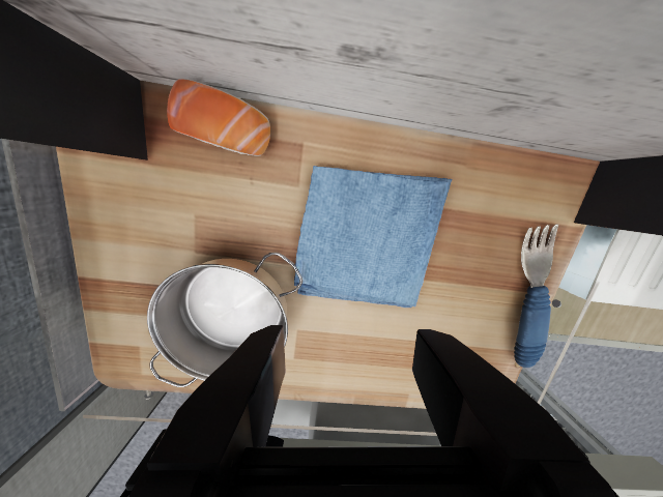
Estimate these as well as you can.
[request] Is the gap between the camera and the silver metal pot at <190, 334> smaller than 10 in?
1: Yes
2: No
[reply] 1
[request] Range to the blue cloth at <386, 232>?
1: 41.0 in
2: 22.4 in
3: 12.2 in
4: 6.7 in
[reply] 4
[request] What's the distance between the fork at <538, 300> and the spot at <179, 125>?
1: 48.4 in
2: 23.5 in
3: 100.0 in
4: 11.4 in
[reply] 4
[request] which is nearer, the spot at <572, 350> or the fork at <538, 300>
1: the fork at <538, 300>
2: the spot at <572, 350>
[reply] 1
[request] What's farther from the viewpoint: the spot at <420, 225> or the toy salmon sushi at <238, 118>?
1: the toy salmon sushi at <238, 118>
2: the spot at <420, 225>
[reply] 2
[request] Checking: how far is the spot at <179, 125> from my camera right now?
1: 15.5 in
2: 8.8 in
3: 27.1 in
4: 5.0 in
[reply] 4
[request] Between the toy salmon sushi at <238, 118> and the blue cloth at <386, 232>, what's the distance?
1: 3.4 in
2: 6.9 in
3: 4.8 in
[reply] 3
[request] hey which is further back, the spot at <213, 382> or the spot at <220, 94>
1: the spot at <220, 94>
2: the spot at <213, 382>
[reply] 1
